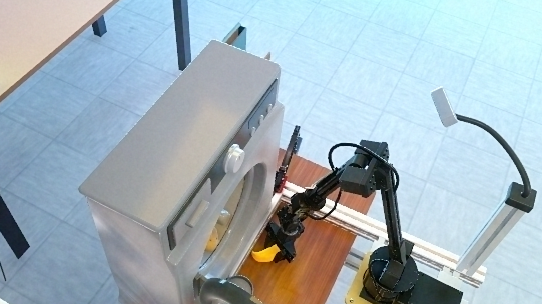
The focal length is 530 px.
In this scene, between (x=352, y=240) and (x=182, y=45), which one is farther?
(x=182, y=45)

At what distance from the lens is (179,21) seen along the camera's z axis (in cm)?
239.9

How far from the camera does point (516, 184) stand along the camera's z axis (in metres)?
1.002

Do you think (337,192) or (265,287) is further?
(337,192)

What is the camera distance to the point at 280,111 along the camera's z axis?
1008 millimetres

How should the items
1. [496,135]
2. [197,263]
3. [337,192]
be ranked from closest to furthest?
[197,263] < [496,135] < [337,192]

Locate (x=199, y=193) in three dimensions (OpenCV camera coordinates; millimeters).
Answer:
(-107, 62, 797)

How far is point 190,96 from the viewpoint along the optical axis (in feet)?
2.882

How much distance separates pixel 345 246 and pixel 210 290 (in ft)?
1.599

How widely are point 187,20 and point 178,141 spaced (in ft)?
5.696

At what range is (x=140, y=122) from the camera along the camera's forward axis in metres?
0.836

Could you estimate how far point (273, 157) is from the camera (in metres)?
1.097

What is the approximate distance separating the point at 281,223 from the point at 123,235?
42.7 centimetres

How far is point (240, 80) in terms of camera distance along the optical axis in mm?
910

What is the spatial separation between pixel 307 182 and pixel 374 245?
0.250 m

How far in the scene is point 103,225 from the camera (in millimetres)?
816

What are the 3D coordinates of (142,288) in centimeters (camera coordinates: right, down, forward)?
(-22.9, 24.4, 95.0)
